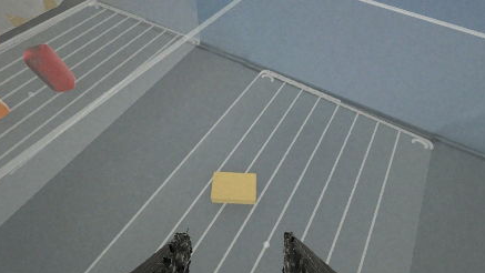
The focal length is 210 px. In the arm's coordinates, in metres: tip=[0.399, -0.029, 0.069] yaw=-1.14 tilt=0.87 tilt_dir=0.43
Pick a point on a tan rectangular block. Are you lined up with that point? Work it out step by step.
Tan rectangular block: at (221, 185)
Where the gripper would land if it went straight down: (236, 251)
Error right in the picture ≈ -0.012 m
Error up in the picture ≈ 0.043 m
Picture right, in the arm's axes = (cos(yaw), sin(yaw)) = (cos(-1.14), sin(-1.14)) = (0.418, -0.909)
Picture up, in the arm's axes = (-sin(yaw), cos(yaw)) = (0.909, 0.418)
Move = error right × picture right + error up × picture up = -0.012 × (0.418, -0.909) + 0.043 × (0.909, 0.418) = (0.034, 0.029) m
New position = tip + move = (0.399, -0.029) + (0.034, 0.029) = (0.433, 0.000) m
Distance to move = √(0.034² + 0.029²) = 0.045 m
Lined up (within 0.02 m)? 0.045 ≥ 0.02, so no
